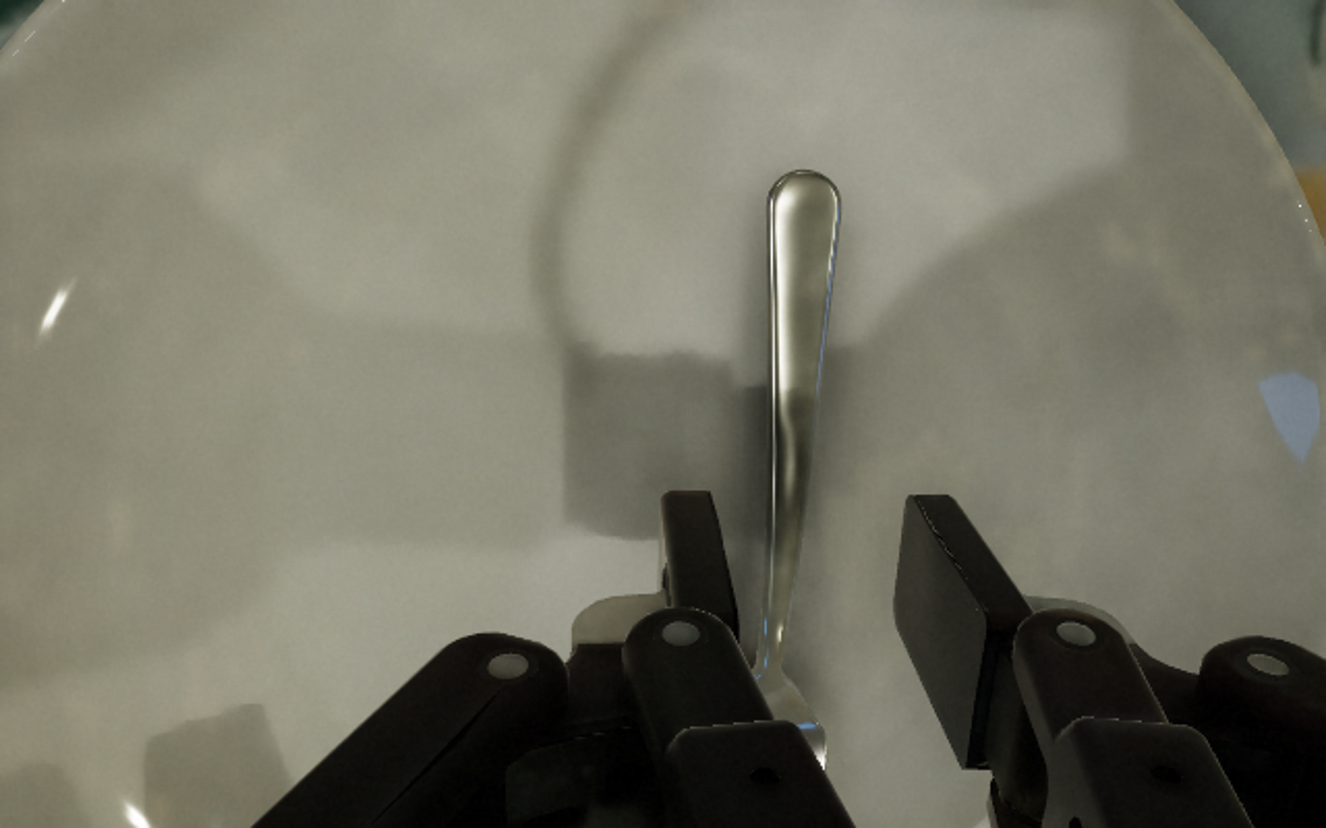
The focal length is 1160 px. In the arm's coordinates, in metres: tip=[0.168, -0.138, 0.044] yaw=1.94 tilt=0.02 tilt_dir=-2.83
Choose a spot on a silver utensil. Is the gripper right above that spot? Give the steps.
Silver utensil: at (809, 218)
Where the gripper would land: (789, 518)
Offset right in the image ≈ 0.001 m
Offset up in the image ≈ 0.046 m
Image right, in the arm's axes = (cos(yaw), sin(yaw)) = (cos(1.94), sin(1.94)) = (-0.361, 0.933)
Image up, in the arm's axes = (-sin(yaw), cos(yaw)) = (-0.933, -0.361)
Move = offset right × image right + offset up × image up = 0.001 × (-0.361, 0.933) + 0.046 × (-0.933, -0.361) = (-0.043, -0.016) m
Goal = tip + move = (0.168, -0.138) + (-0.043, -0.016) = (0.125, -0.154) m
Length of the move = √((-0.043)² + (-0.016)²) = 0.046 m
Lined up (within 0.02 m)? 0.046 ≥ 0.02, so no
